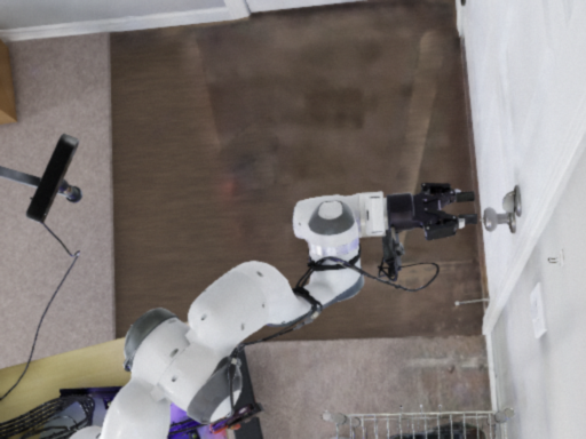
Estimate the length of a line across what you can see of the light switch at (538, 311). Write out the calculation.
True size ≈ 8.2 cm
Opposite edges: (535, 285), (541, 334)
Apparent size = √((541 - 535)² + (334 - 285)²) = 49 px
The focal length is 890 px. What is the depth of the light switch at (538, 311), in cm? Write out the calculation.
Distance = focal length × true size / apparent size = 890 × 8.2 / 49 = 148.9 cm
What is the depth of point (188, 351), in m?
1.448
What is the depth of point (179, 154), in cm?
304.2
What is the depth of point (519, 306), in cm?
183.5
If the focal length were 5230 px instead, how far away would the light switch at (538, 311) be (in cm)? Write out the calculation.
Distance = focal length × true size / apparent size = 5230 × 8.2 / 49 = 875.2 cm
